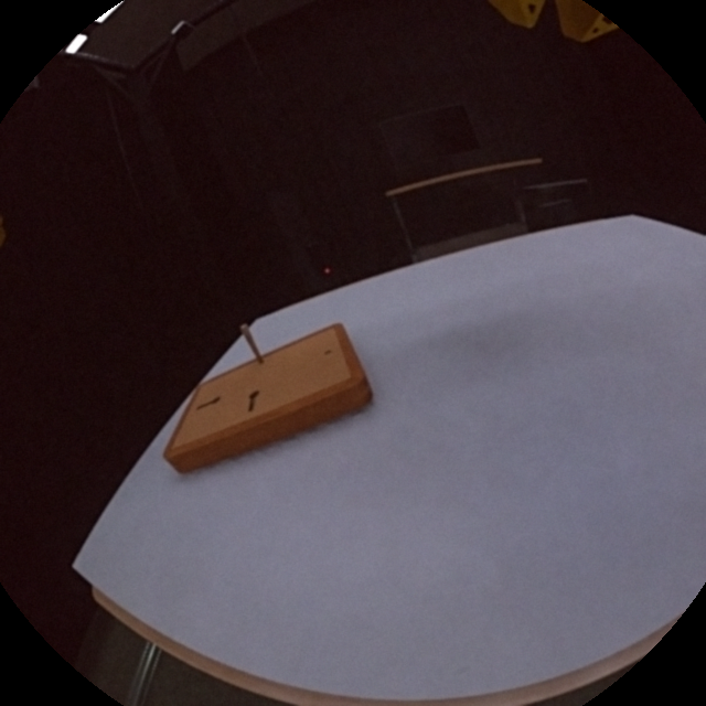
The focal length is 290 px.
In camera coordinates, point (585, 260) has a depth of 25.4cm.
The depth of point (156, 388) exceeds that of point (384, 492) by 81.9cm.
Measured from the camera, point (640, 364) is 11.5cm away.
